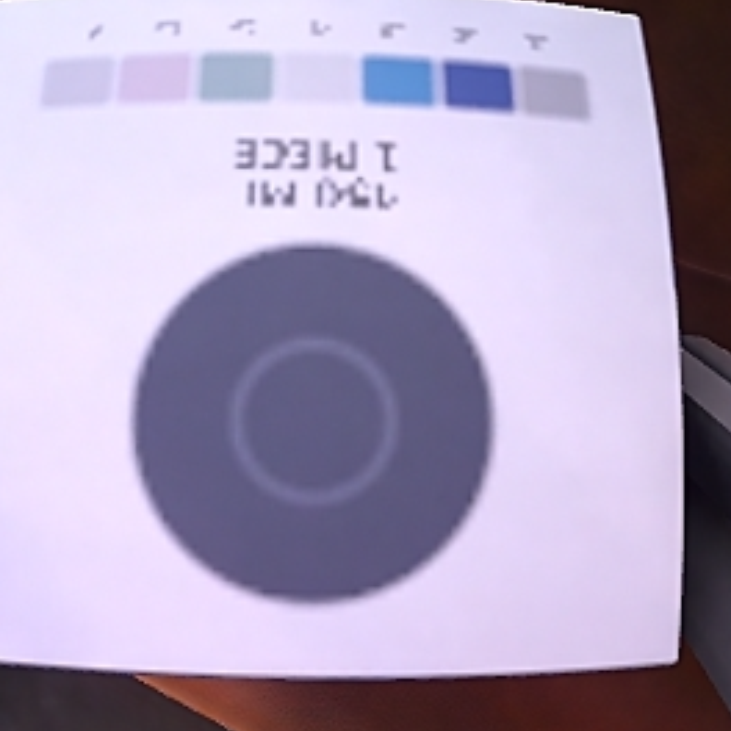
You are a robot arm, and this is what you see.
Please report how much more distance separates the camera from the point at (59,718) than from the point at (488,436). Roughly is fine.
The point at (59,718) is 81 centimetres farther back.
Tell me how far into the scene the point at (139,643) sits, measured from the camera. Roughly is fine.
The point at (139,643) sits about 6 centimetres away.
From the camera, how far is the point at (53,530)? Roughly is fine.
About 6 centimetres from the camera.
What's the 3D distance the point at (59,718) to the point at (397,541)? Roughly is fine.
Estimated: 99 centimetres.
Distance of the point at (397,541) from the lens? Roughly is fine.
The point at (397,541) sits about 7 centimetres away.
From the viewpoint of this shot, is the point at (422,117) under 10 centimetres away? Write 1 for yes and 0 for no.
1
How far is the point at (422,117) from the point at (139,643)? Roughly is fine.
Around 5 centimetres, point to point.
